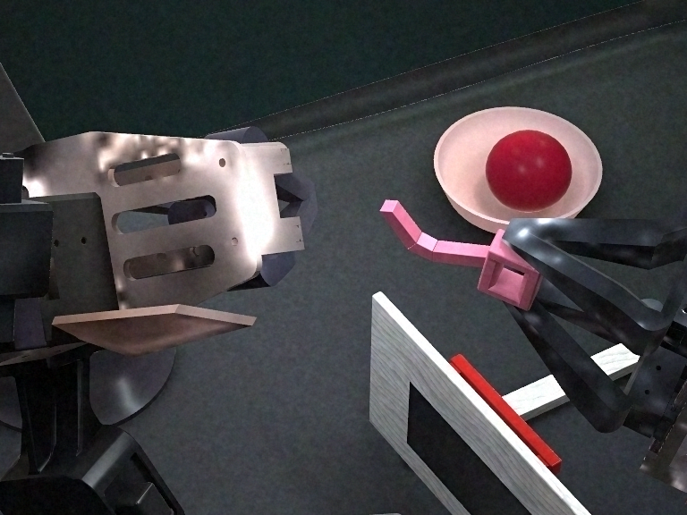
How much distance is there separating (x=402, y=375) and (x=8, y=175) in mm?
458

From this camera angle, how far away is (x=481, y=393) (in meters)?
0.973

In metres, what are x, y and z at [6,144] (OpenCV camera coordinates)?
(-0.281, -0.094, 1.637)

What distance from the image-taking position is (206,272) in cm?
61.2

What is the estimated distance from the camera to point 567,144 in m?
1.213

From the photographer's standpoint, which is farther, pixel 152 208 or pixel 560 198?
pixel 560 198

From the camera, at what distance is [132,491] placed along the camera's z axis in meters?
0.614

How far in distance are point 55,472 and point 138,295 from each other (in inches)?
2.46

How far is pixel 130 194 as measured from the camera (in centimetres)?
62.9

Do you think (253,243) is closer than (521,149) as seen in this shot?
Yes

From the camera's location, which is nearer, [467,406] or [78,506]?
[78,506]

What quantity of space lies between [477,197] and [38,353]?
60.6cm

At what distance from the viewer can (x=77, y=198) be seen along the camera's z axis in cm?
62.8

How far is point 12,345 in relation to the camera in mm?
601

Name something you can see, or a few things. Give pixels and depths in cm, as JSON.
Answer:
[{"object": "door", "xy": [506, 459], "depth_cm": 94.5}, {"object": "red ball", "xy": [535, 180], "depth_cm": 116.2}, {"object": "pink toy utensil", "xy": [513, 286], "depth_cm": 76.0}]

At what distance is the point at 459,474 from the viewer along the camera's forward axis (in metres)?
1.001

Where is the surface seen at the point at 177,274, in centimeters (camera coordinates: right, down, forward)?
(-5.2, 0.5, 61.9)

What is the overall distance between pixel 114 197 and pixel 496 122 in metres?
0.614
